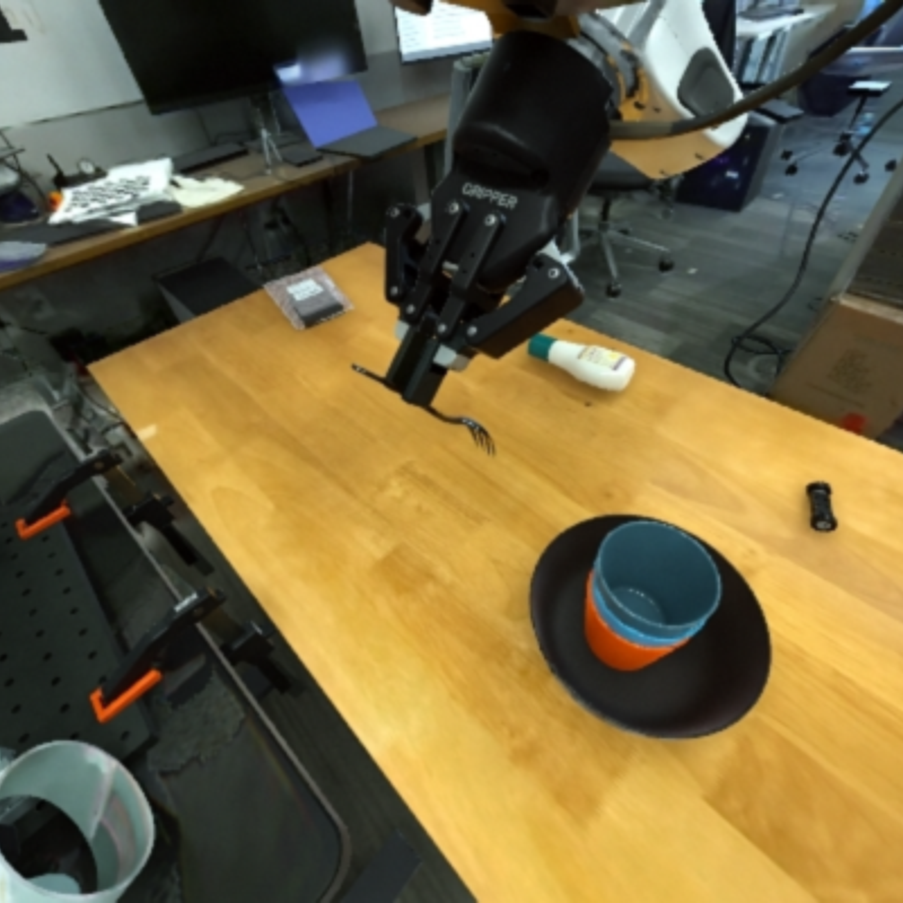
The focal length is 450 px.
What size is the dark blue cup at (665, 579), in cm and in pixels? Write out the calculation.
True size: about 7.9 cm
Endpoints: (596, 579), (719, 579)
Apparent size = 719 - 596 = 123 px
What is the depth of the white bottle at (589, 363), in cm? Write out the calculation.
True size: about 11.7 cm
Endpoints: (548, 350), (629, 377)
Apparent size = sqrt((629 - 548)^2 + (377 - 350)^2) = 85 px
Distance = focal length * true size / apparent size = 450 * 11.7 / 85 = 61.9 cm
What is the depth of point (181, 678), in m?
0.337
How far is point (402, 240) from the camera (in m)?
0.262
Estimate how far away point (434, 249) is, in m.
0.240
